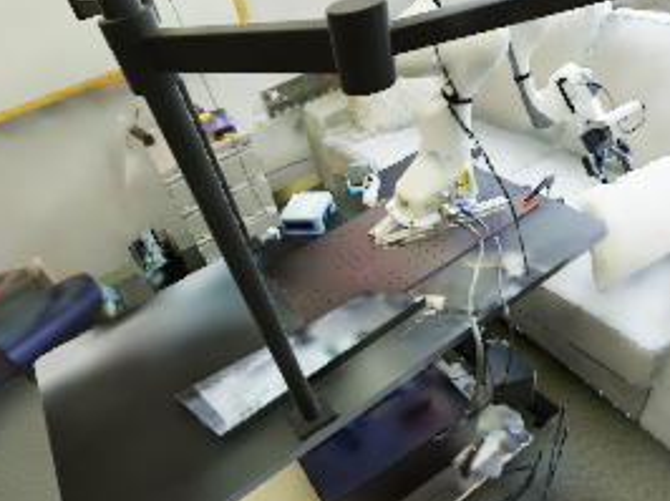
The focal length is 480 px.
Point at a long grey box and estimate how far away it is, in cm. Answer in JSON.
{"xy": [369, 308], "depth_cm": 97.3}
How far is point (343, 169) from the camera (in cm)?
230.0
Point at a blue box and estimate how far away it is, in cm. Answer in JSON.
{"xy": [316, 215], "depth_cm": 121.8}
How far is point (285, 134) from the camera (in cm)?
264.2
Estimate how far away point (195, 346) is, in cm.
104.3
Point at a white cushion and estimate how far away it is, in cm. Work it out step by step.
Location: (656, 227)
Edges: (619, 177), (657, 258)
Size in the image = √((657 - 619)² + (258 - 177)²) = 89 px
Physical size ≈ 24.5 cm
Distance from the camera = focal length · physical size / size in the image = 480 · 24.5 / 89 = 132.1 cm
